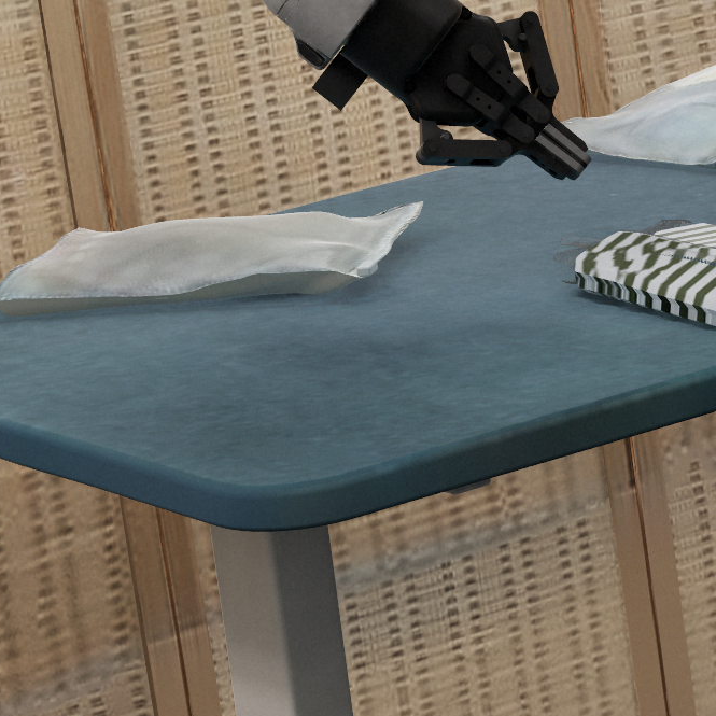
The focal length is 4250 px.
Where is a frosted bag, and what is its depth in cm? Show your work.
Position in the image: (243, 255)
Edges: (6, 275), (390, 246)
Size in the image = sqrt((390 - 6)^2 + (275 - 246)^2) = 385 px
Real size ≈ 27.9 cm
Depth = focal length * real size / size in the image = 4250 * 27.9 / 385 = 308.0 cm
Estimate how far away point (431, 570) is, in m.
3.809
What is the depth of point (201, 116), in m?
3.640
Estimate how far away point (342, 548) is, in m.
3.761
